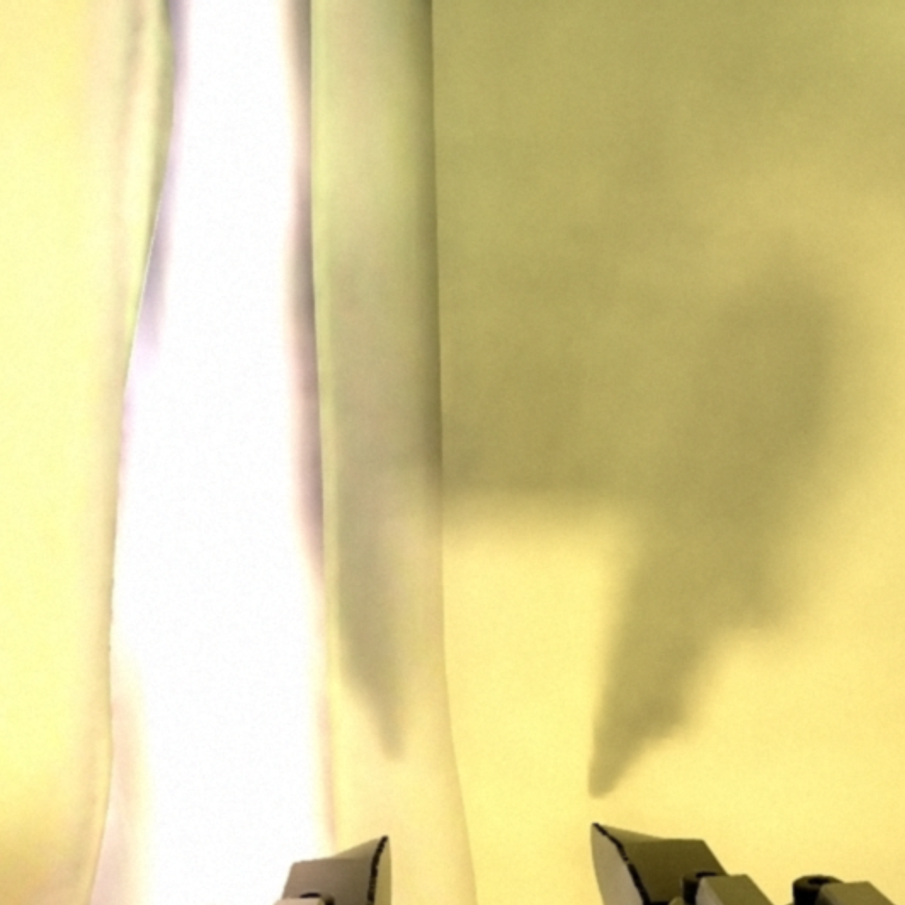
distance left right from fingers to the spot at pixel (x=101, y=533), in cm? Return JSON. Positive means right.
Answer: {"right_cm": -7.0}
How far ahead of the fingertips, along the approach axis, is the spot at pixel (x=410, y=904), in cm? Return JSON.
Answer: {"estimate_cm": 3.0}
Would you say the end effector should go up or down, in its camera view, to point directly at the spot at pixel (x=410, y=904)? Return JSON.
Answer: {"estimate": "down"}
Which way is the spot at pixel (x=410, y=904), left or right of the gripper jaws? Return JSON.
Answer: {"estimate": "left"}
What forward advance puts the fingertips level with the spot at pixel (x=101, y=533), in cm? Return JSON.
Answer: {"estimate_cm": 1.1}
